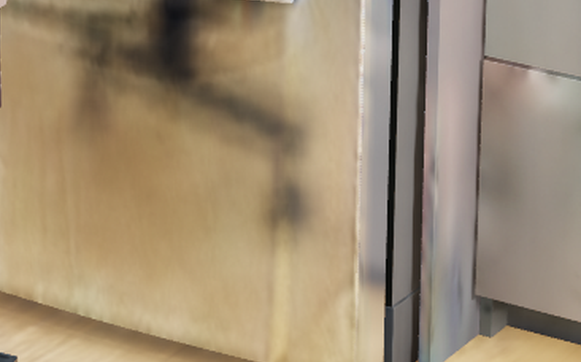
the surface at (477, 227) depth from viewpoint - 4.21 metres
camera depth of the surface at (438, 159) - 4.08 metres
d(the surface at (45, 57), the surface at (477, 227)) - 0.57 metres
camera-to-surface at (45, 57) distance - 4.14 metres
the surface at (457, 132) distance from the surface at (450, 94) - 0.06 metres
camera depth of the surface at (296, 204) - 4.03 metres
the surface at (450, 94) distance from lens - 4.06 metres
